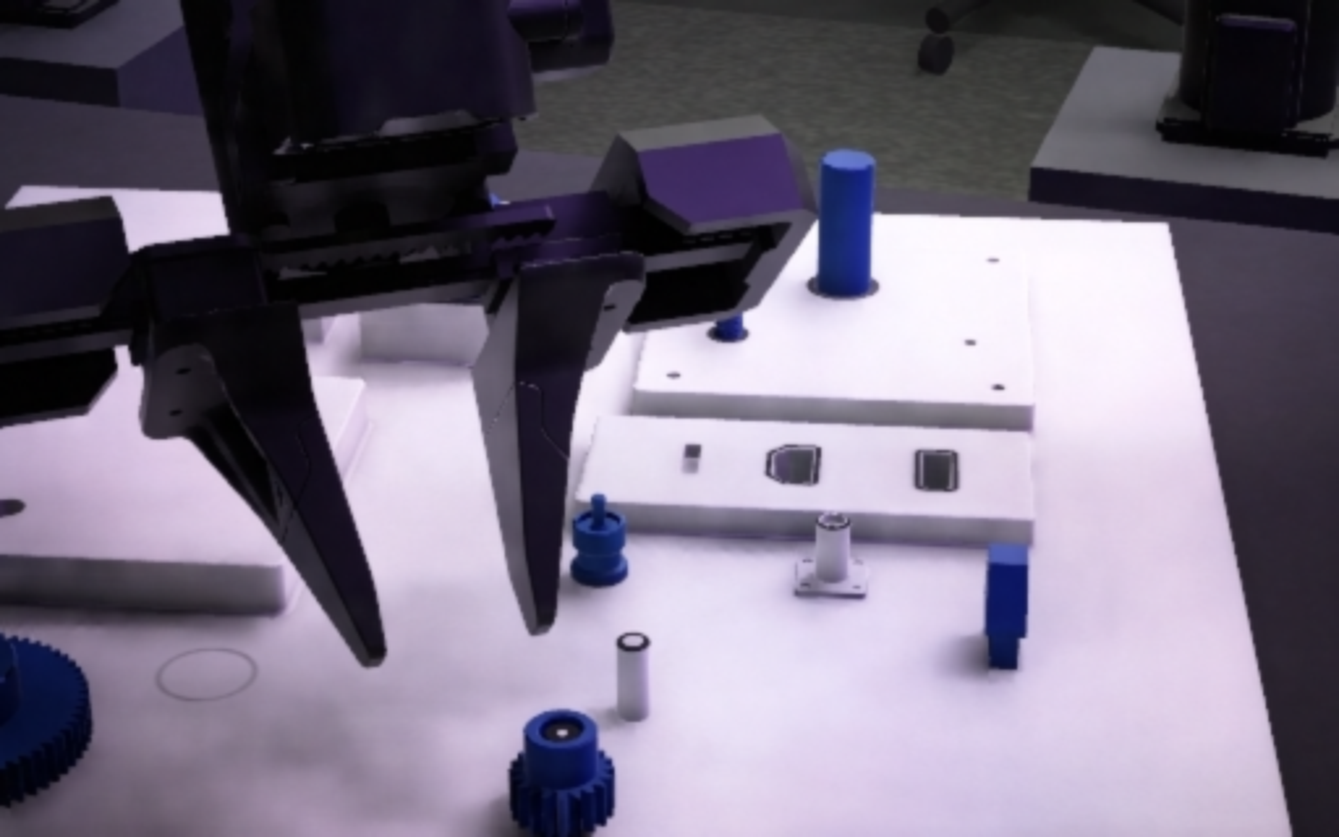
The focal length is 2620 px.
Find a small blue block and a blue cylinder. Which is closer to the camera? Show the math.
Small blue block: pixel (1010, 558), depth ≈ 60.3 cm
Blue cylinder: pixel (840, 194), depth ≈ 76.6 cm
Comparison: 60.3 < 76.6
Closer to the camera: small blue block
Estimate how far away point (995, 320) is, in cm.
76.4
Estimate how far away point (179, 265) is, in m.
0.53
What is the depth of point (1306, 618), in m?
0.64
